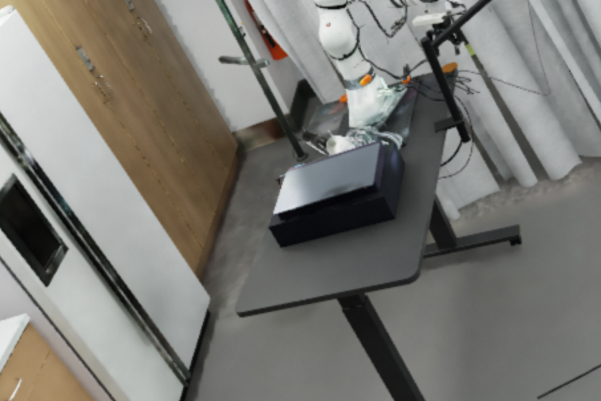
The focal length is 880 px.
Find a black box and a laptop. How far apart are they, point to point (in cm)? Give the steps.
Black box: pixel (295, 226), depth ≈ 275.2 cm
Laptop: pixel (354, 166), depth ≈ 274.5 cm
Gap in the image plane ≈ 26.5 cm
Depth gap = 275.2 − 274.5 = 0.7 cm
Total distance = √(gap in the image plane² + depth gap²) = √(26.5² + 0.7²) = 26.5 cm
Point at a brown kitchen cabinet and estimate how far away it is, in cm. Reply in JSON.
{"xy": [15, 388], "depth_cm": 300.6}
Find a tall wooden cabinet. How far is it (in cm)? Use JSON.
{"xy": [150, 77], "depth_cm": 456.2}
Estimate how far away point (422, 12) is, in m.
3.634
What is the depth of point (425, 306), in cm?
363.6
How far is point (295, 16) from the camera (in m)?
3.716
